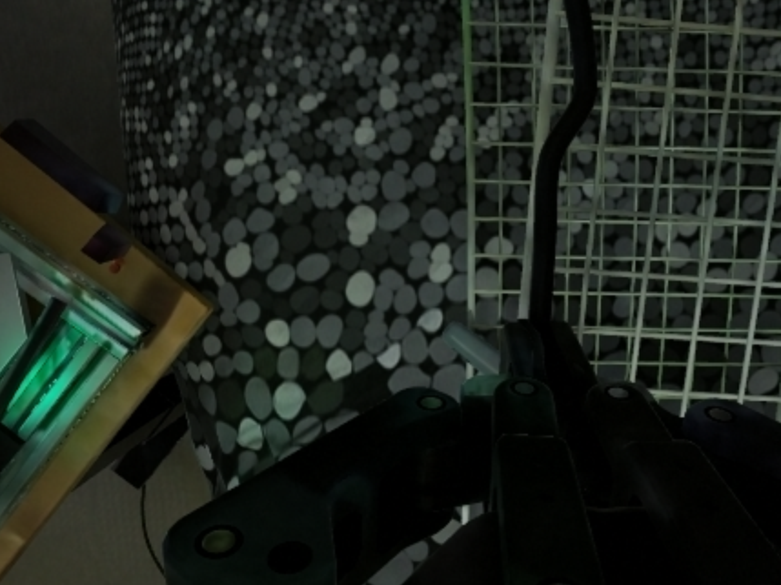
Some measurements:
Robot self-check: advance 8 cm in gripper direction; still short of the white wire rack @ x=608, y=68? (yes/no)
Yes.

Does the robot need to move its hand up or down, as its camera sees things, to point at the white wire rack @ x=608, y=68?
up

lateral offset of the white wire rack @ x=608, y=68 from the gripper fingers in cm? Number only. Use signs: + is right.
4.9

